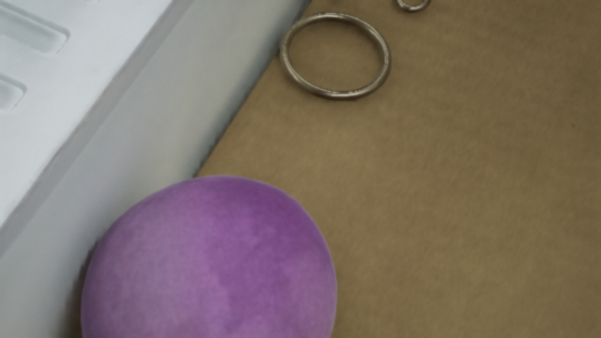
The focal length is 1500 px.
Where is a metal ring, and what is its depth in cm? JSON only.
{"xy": [388, 56], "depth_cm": 46.7}
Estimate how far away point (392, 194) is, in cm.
43.6
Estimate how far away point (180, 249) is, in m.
0.35
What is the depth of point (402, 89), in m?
0.46
